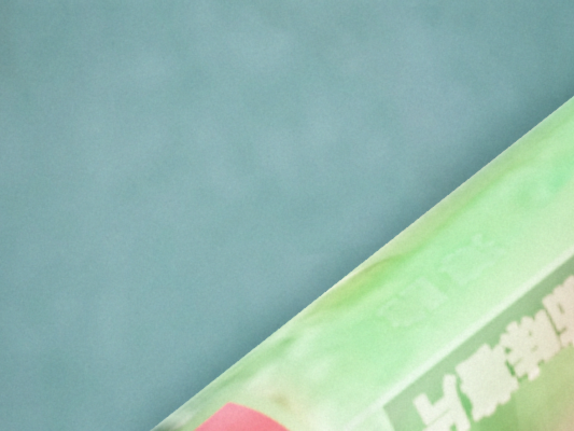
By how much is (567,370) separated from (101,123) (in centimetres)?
13.3

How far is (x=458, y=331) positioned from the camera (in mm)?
518

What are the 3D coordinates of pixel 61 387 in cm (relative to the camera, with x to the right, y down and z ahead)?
(-5.1, 3.9, 56.8)

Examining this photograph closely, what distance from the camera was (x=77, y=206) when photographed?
1.914 feet

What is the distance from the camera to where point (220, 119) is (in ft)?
1.958

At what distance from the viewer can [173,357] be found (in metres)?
0.575

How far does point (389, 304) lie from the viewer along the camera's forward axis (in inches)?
20.63

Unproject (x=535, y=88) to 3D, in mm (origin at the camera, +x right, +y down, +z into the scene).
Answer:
(60, -31, 614)

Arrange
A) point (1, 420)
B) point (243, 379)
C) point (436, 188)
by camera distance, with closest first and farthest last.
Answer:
1. point (243, 379)
2. point (1, 420)
3. point (436, 188)

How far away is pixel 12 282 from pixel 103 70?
5.7cm

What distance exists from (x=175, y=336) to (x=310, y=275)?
36 millimetres

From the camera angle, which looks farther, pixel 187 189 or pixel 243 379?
pixel 187 189

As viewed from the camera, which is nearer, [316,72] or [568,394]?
[568,394]

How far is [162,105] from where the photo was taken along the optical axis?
1.954 ft

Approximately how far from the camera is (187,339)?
0.577 metres

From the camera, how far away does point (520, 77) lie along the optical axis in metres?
0.614

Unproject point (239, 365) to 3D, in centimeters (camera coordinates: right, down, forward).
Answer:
(-1.0, 3.2, 52.9)

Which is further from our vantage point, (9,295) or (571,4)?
(571,4)

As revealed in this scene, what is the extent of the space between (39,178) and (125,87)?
1.22 inches

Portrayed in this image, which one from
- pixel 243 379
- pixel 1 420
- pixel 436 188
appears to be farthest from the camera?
pixel 436 188

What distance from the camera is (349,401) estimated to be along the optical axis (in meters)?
0.510

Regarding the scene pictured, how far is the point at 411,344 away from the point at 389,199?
3.38 inches

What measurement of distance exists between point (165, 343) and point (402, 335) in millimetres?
77
